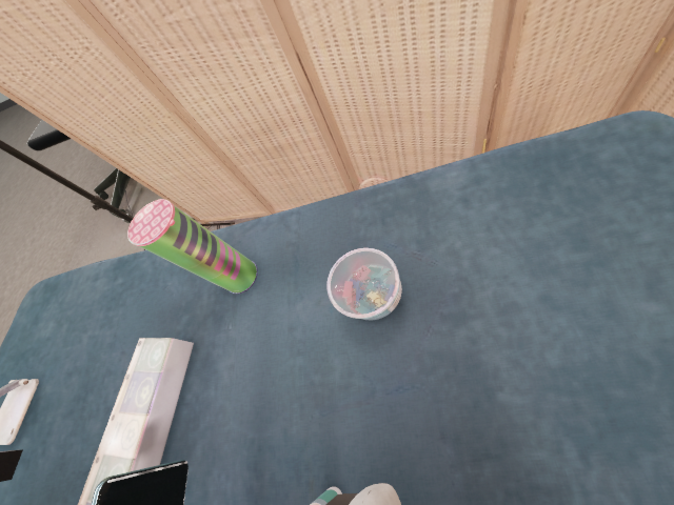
Find the distance between the white phone stand at [15, 416] and pixel [251, 172]. I need it in centimeters. Format: JSON
=> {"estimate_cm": 97.2}
depth from camera for the green chips can at [190, 249]
I need it in centimeters. Format: JSON
=> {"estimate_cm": 41.1}
Hey, which is nearer the camera, the white phone stand at [15, 416] or pixel [178, 199]? Format: JSON
=> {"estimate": "white phone stand at [15, 416]"}
